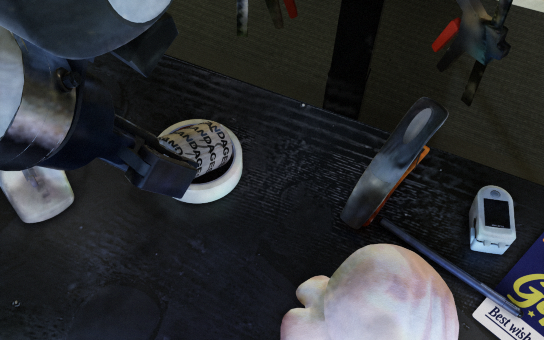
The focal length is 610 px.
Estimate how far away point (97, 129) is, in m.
0.41
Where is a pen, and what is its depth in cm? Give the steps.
Pixel: (417, 244)
Edges: (379, 218), (523, 315)
Size in the image = √((523 − 379)² + (315 − 218)²) = 174 px
Actual size ≈ 15.8 cm
Depth = focal length × actual size ÷ size in the image = 610 × 15.8 ÷ 174 = 55.4 cm
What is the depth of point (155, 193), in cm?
63.2
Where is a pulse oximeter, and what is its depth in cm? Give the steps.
Pixel: (488, 229)
Edges: (490, 185), (493, 253)
Size in the image = √((493 − 490)² + (253 − 185)²) = 68 px
Actual size ≈ 6.8 cm
Depth = focal length × actual size ÷ size in the image = 610 × 6.8 ÷ 68 = 61.0 cm
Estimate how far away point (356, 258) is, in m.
0.47
